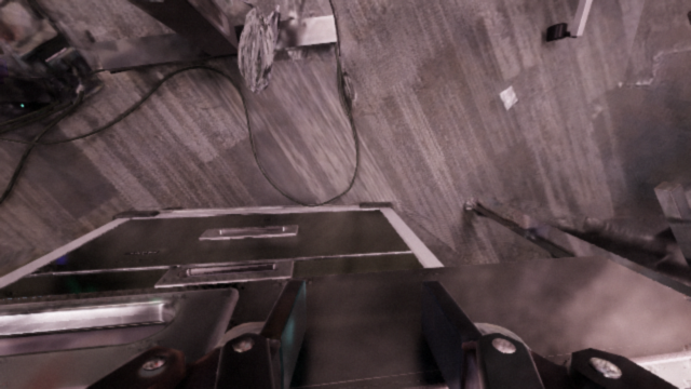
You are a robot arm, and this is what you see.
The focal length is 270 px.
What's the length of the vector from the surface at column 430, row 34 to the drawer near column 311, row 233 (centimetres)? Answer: about 70.7 cm
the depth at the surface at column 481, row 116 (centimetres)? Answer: about 90.2 cm
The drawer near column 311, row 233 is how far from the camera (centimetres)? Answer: about 58.0 cm
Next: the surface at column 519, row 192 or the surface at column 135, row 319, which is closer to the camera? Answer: the surface at column 135, row 319
